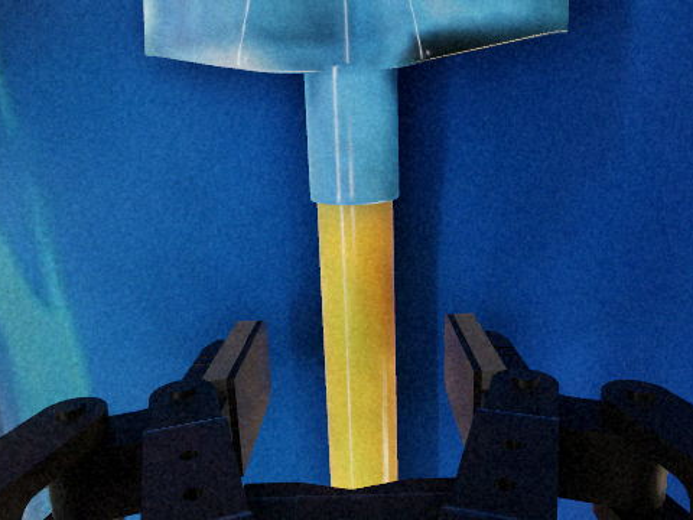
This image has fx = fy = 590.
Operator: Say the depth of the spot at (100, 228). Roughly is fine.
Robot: About 16 centimeters
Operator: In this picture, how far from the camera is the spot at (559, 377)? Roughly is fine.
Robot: About 17 centimeters
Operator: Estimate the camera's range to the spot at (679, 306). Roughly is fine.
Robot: About 17 centimeters
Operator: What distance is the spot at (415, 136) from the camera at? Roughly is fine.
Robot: About 16 centimeters
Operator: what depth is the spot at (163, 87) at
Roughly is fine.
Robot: About 15 centimeters
